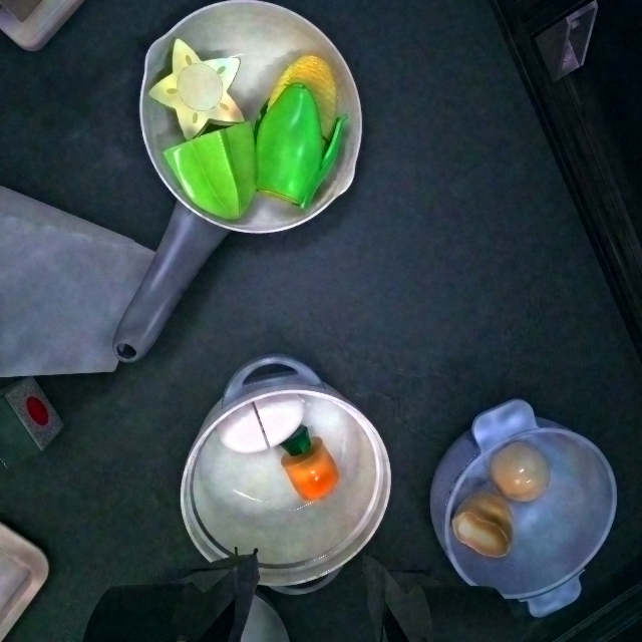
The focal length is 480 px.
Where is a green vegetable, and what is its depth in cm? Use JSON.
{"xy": [283, 173], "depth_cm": 25.1}
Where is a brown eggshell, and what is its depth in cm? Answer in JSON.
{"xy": [477, 512], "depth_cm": 32.2}
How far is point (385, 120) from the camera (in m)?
0.30
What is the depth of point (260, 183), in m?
0.26
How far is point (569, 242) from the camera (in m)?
0.34
